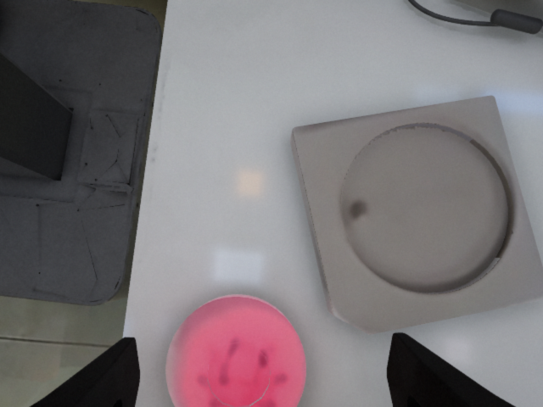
The span of the grey square mold located at column 439, row 209 from edge to edge is 0.08 metres.
From where the picture was taken, the grey square mold located at column 439, row 209 is about 0.16 metres away.
